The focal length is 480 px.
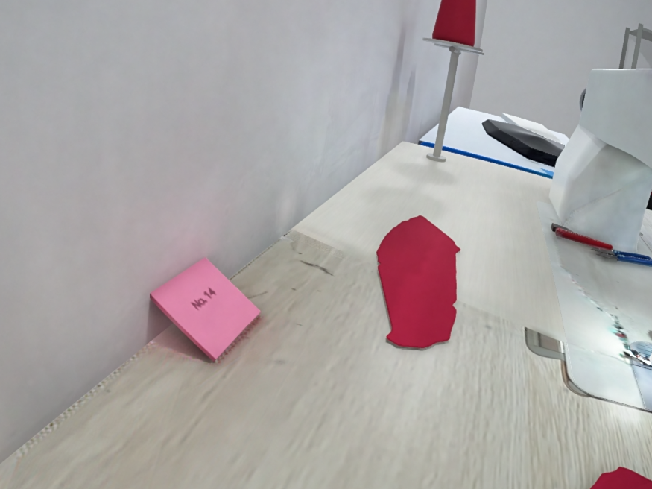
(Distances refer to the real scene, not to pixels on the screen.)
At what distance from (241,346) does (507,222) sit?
1.341 ft

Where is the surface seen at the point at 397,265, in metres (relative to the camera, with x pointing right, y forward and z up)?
(0.061, 0.401, -0.018)

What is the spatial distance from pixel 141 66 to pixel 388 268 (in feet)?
0.852

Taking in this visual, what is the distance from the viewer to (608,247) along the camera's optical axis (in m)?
0.525

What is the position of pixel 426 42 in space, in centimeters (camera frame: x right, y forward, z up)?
(22.0, 94.7, 43.1)

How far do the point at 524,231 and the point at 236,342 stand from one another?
1.325 feet

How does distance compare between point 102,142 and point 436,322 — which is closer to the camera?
point 102,142

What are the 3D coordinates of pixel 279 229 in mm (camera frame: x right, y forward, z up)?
(-42, 421, 13)

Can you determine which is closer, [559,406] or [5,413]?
[5,413]

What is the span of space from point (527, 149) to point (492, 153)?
123 mm

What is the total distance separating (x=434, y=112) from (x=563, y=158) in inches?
29.73

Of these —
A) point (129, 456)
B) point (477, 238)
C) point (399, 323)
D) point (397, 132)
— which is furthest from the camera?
point (397, 132)

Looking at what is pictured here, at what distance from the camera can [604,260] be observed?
498mm

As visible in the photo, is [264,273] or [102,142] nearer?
[102,142]

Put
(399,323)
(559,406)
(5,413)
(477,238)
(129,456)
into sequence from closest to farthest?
(5,413), (129,456), (559,406), (399,323), (477,238)

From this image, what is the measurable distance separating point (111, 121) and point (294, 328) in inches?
6.74

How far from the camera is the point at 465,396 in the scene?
0.260 metres

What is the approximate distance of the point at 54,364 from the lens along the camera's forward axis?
0.190 meters

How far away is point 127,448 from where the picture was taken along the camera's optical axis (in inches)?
7.46

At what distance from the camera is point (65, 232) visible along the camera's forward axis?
18.1cm

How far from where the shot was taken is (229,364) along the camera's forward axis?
258mm

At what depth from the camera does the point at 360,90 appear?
55.2 centimetres

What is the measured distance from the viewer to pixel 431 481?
0.200 metres
